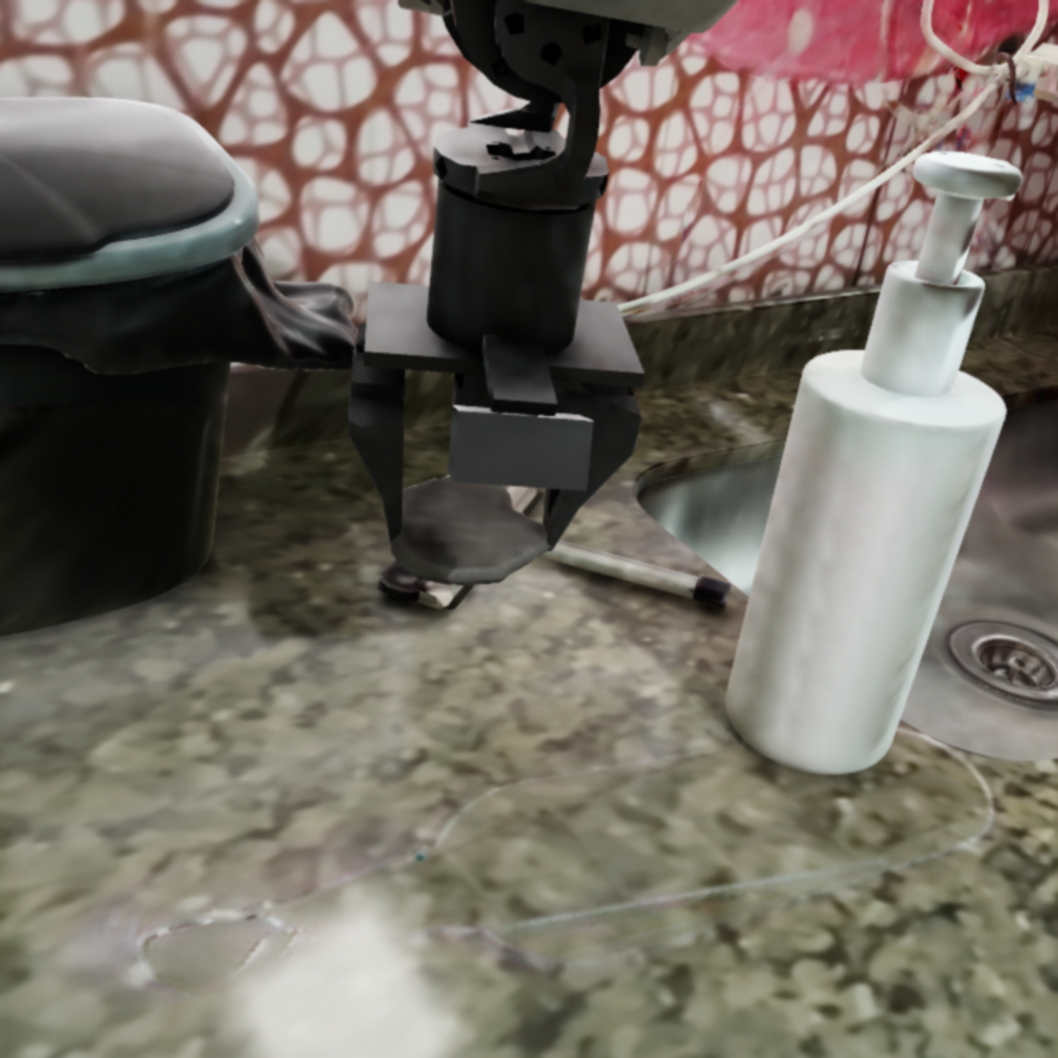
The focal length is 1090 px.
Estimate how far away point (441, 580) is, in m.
0.44
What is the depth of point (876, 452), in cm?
38.3
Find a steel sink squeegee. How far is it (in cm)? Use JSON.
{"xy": [594, 558], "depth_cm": 57.1}
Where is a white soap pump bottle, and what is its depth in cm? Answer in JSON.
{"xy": [869, 500], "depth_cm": 39.2}
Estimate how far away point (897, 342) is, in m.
0.38
